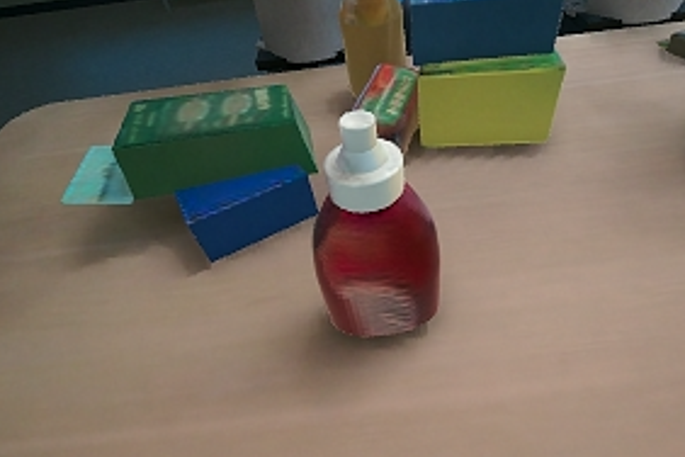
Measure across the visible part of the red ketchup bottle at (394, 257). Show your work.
Physical size ≈ 7.5 cm
Endpoints: (316, 270), (439, 250)
Size in the image = √((439 − 316)² + (270 − 250)²) = 125 px
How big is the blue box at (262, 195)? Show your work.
Physical size ≈ 10.4 cm
Endpoints: (189, 229), (308, 175)
Size in the image = √((308 − 189)² + (229 − 175)²) = 131 px
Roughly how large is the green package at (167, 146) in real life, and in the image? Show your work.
Physical size ≈ 21.1 cm
Endpoints: (82, 160), (307, 124)
Size in the image = √((307 − 82)² + (160 − 124)²) = 228 px
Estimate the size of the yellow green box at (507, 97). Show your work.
Physical size ≈ 13.5 cm
Endpoints: (417, 102), (558, 95)
Size in the image = √((558 − 417)² + (102 − 95)²) = 141 px
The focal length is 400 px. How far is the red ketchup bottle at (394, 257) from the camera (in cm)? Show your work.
Depth = focal length × physical size / size in the image = 400 × 7.5 / 125 = 24.0 cm
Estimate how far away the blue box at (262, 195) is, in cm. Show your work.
Depth = focal length × physical size / size in the image = 400 × 10.4 / 131 = 31.8 cm
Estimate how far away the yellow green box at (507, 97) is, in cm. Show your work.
Depth = focal length × physical size / size in the image = 400 × 13.5 / 141 = 38.3 cm
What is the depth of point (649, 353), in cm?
26.2
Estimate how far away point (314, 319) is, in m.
0.30
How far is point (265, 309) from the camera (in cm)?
31.2
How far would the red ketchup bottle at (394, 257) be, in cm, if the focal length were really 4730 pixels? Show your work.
Depth = focal length × physical size / size in the image = 4730 × 7.5 / 125 = 283.8 cm
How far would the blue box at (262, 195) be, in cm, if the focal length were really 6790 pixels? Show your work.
Depth = focal length × physical size / size in the image = 6790 × 10.4 / 131 = 539.1 cm
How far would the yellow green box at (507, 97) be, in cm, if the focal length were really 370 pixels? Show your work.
Depth = focal length × physical size / size in the image = 370 × 13.5 / 141 = 35.4 cm
